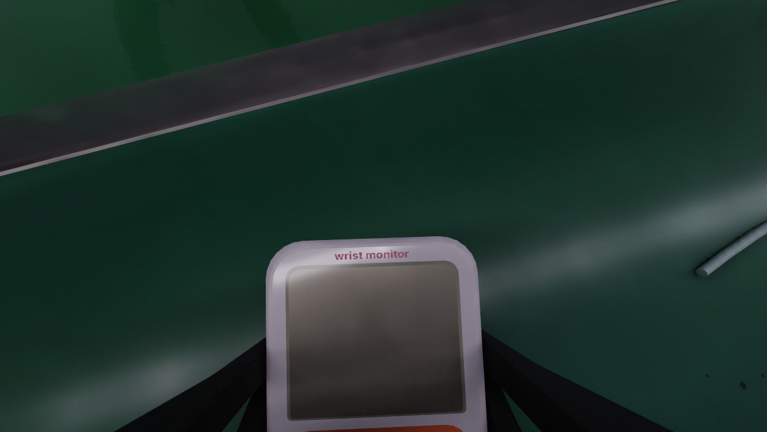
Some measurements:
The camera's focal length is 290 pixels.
The axial distance from the jaws to the grey tube near (726, 256) is 2.1 inches.
Seen from the wrist camera, the grey tube near (726, 256) is offset from the fingertips by 7.7 inches to the right.
Looking through the wrist camera, the vertical separation between the gripper's forward line and the grey tube near (726, 256) is 0.3 inches up.
